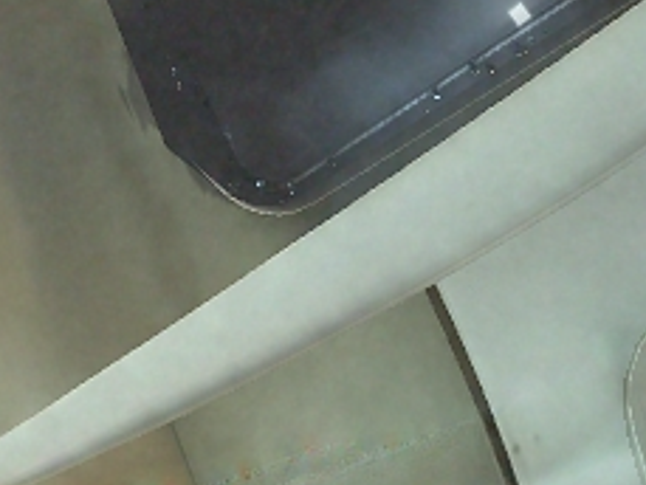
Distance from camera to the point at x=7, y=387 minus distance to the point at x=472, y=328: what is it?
-42 mm.
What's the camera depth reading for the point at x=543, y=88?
101 mm.
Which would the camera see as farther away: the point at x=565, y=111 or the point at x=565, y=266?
The point at x=565, y=266.
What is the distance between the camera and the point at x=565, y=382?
251 mm.
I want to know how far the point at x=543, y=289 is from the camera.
259 mm.
